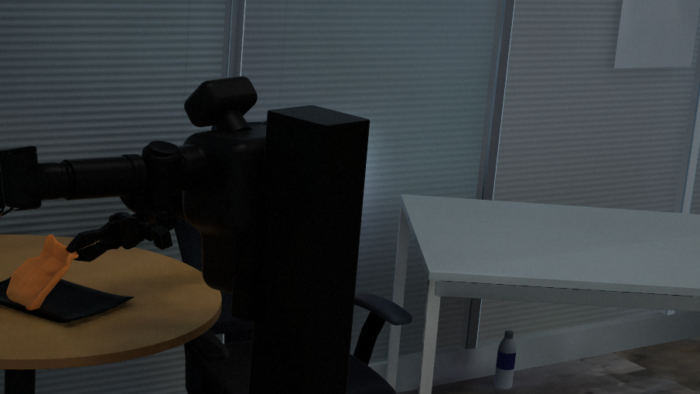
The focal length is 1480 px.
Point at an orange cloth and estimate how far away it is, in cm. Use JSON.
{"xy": [51, 262], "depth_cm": 364.2}
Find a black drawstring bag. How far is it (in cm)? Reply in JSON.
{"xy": [61, 309], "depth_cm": 359.9}
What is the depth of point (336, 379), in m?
3.320
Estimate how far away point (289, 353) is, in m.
3.259
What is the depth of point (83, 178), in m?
3.057
